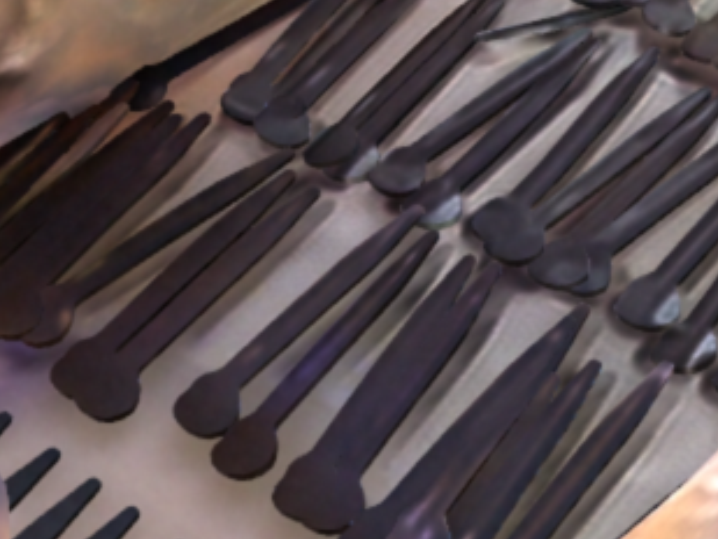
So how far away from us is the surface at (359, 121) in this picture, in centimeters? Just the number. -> 58.0
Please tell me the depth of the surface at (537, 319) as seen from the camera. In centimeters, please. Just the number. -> 53.1
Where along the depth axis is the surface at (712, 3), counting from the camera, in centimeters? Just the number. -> 61.4
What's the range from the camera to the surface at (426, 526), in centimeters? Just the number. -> 47.6
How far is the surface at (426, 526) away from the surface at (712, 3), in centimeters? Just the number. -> 23.3
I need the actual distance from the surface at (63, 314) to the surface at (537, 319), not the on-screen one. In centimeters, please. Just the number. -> 13.6
